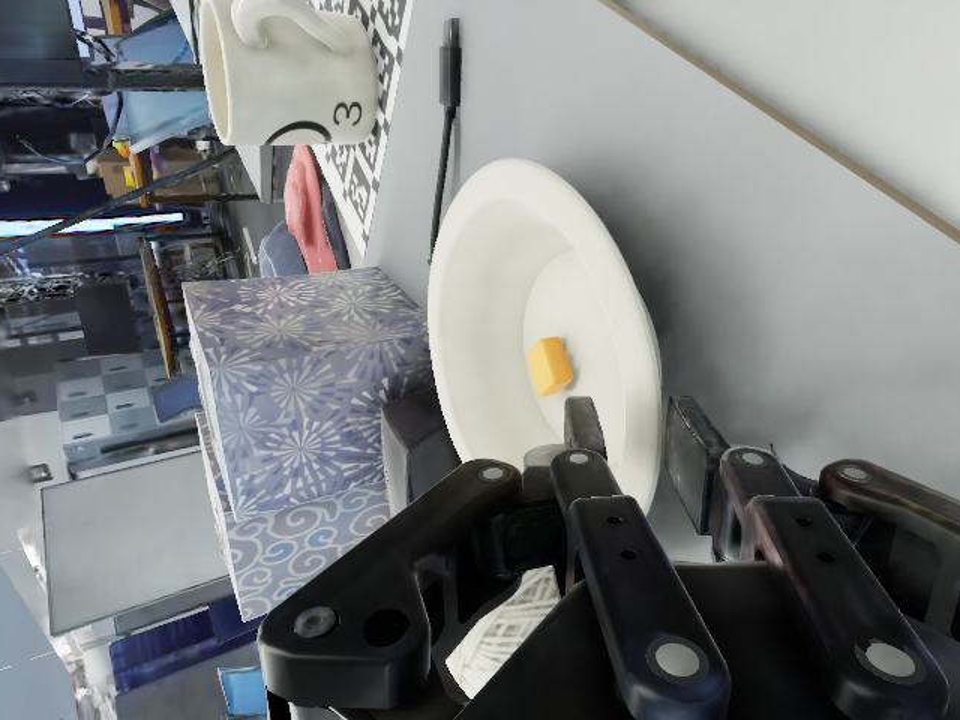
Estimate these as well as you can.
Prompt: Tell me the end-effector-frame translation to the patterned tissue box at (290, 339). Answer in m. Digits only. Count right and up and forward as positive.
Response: (-0.158, -0.021, 0.163)

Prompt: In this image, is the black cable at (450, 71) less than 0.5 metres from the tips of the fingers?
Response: yep

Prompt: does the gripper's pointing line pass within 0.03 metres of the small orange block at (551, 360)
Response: yep

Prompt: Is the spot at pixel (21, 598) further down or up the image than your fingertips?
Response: down

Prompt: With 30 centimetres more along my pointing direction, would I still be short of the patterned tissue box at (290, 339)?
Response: nope

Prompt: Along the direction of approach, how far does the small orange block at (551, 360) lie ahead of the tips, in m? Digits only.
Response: 0.084

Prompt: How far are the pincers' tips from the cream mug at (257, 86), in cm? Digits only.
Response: 31.9

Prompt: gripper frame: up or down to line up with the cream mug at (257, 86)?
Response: up

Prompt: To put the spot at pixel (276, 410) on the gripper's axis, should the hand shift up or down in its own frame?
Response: down

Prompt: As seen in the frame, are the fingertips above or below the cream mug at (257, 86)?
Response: below

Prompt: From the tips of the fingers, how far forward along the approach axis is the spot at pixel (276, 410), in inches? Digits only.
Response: 5.9

